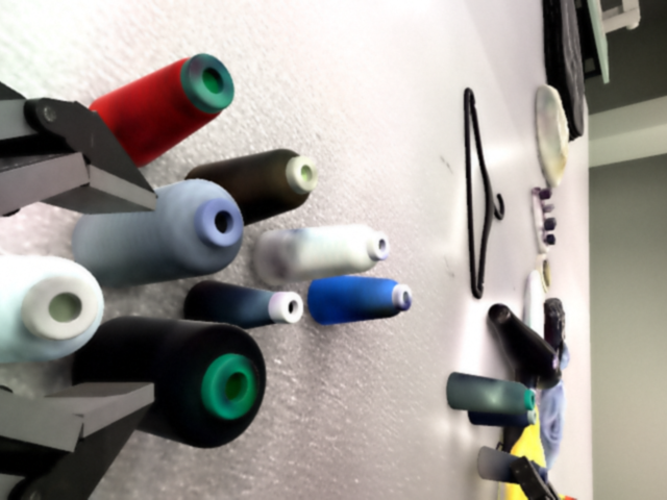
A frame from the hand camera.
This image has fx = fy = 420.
What depth would a depth sensor at the camera report for the spot at (6, 98)?

9.3 cm from the camera.

Give the depth of the spot at (58, 182) relative to the camera.

The camera is 10.1 cm from the spot at (58, 182).

The spot at (58, 182) to the spot at (409, 192), how far?

Just about 52.8 cm.

How far apart are the spot at (485, 61) and the spot at (355, 5) in real space, point to point?

It comes to 51.8 cm.

How far away from the viewer does the spot at (519, 363) sit?

The spot at (519, 363) sits about 82.5 cm away.

Depth-wise, which is further back, the spot at (5, 381) or the spot at (485, 61)?

The spot at (485, 61), I'd say.

The spot at (409, 192) is how far from the camera?

About 59.5 cm.

Depth to the spot at (355, 5), please.

The camera is 52.8 cm from the spot at (355, 5).

